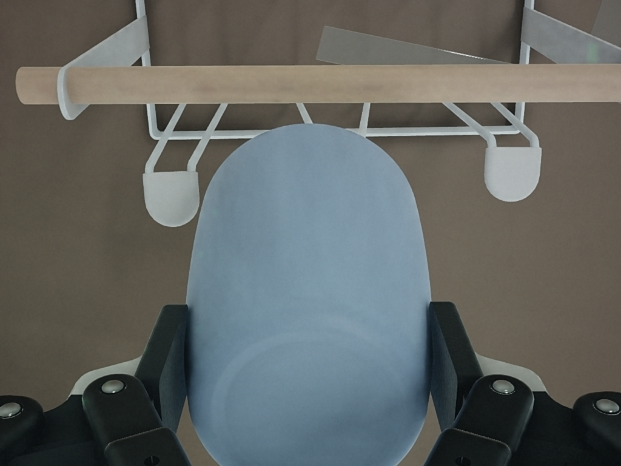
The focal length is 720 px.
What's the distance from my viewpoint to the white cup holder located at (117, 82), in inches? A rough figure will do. 10
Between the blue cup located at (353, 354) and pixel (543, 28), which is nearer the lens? blue cup located at (353, 354)
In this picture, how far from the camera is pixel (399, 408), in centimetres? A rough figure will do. 16
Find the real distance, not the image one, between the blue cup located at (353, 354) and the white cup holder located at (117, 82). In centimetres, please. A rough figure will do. 16
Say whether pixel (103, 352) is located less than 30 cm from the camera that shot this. No
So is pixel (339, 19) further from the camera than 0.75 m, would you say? No
